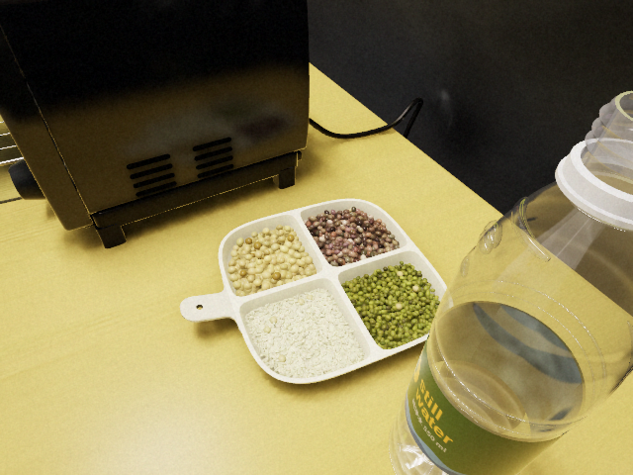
The depth of point (204, 457) is 0.25 metres.
The depth of the black oven power cord at (316, 126) is 0.48 metres.
The depth of point (414, 0) is 0.57 metres.
The depth of point (10, 241) is 0.37 metres.
The depth of point (320, 89) is 0.61 metres.
The depth of point (117, 108) is 0.30 metres.
From where the picture was taken, point (404, 341) is about 0.30 metres away.
distance from point (117, 108) to the black oven power cord at (316, 126) is roughly 0.23 metres
